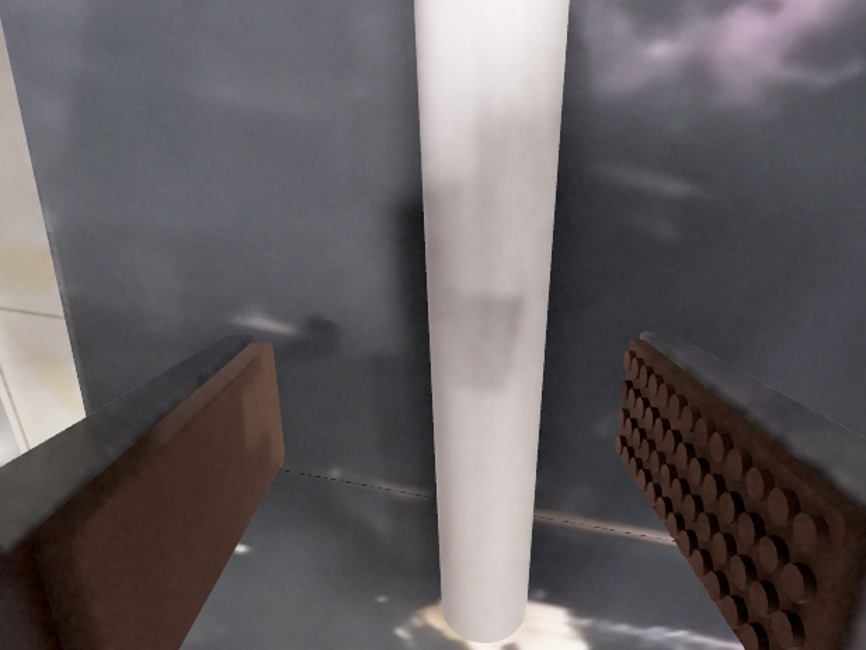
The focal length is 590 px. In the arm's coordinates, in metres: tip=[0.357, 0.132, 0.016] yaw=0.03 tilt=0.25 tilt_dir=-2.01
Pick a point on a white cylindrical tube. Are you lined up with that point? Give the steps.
White cylindrical tube: at (472, 152)
Where the gripper would land: (461, 325)
Offset right in the image ~ 0.001 m
Offset up in the image ~ 0.033 m
Image right, in the arm's axes = (cos(yaw), sin(yaw)) = (cos(0.03), sin(0.03)) = (1.000, 0.030)
Image up, in the arm's axes = (-sin(yaw), cos(yaw)) = (-0.030, 1.000)
Move = offset right * image right + offset up * image up = 0.001 * (1.000, 0.030) + 0.033 * (-0.030, 1.000) = (0.000, 0.033) m
Goal = tip + move = (0.357, 0.132) + (0.000, 0.033) = (0.357, 0.165) m
Distance to move = sqrt(0.000**2 + 0.033**2) = 0.033 m
Lined up (within 0.02 m)? 0.033 >= 0.02, so no
